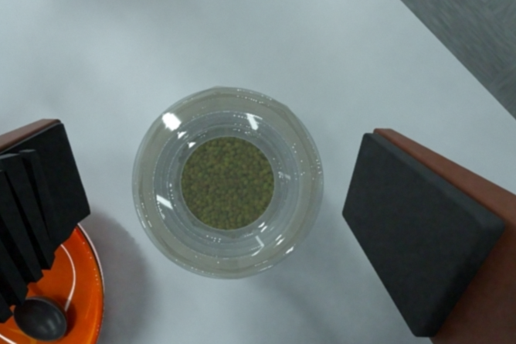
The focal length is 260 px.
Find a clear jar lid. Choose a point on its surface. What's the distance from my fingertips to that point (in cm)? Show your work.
Where the fingertips would meet: at (217, 172), depth ≈ 7.0 cm
Clear jar lid: at (221, 201), depth ≈ 10.2 cm
Forward = object depth - fingertip depth = 10.2 - 7.0 = 3.2 cm
Right of the fingertips ≈ -0.1 cm
Down from the fingertips ≈ 1.1 cm
Total distance = sqrt(forward^2 + right^2 + down^2) = sqrt(3.2^2 + (-0.1)^2 + 1.1^2) = 3.4 cm
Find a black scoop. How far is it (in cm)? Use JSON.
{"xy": [37, 312], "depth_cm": 25.7}
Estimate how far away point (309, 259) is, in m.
0.279
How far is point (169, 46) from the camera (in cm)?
28.2
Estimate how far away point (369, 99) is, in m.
0.282
